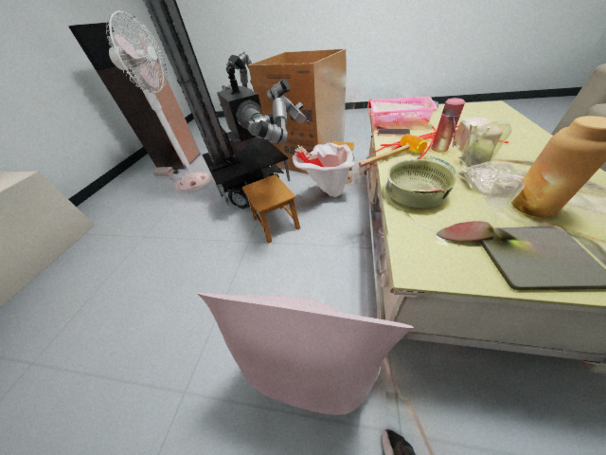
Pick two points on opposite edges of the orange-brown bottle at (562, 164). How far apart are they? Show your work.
Real span ≈ 13.9 cm
Opposite edges: (544, 148), (583, 184)
Apparent span = √((583 - 544)² + (184 - 148)²) = 53 px
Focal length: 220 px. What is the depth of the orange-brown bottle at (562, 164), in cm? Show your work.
Depth = focal length · real span / apparent span = 220 · 13.9 / 53 = 57.7 cm
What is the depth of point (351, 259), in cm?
125.6
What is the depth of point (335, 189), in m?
1.564
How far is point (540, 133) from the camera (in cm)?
106.6
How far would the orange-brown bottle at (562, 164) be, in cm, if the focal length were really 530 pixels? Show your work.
Depth = focal length · real span / apparent span = 530 · 13.9 / 53 = 139.0 cm
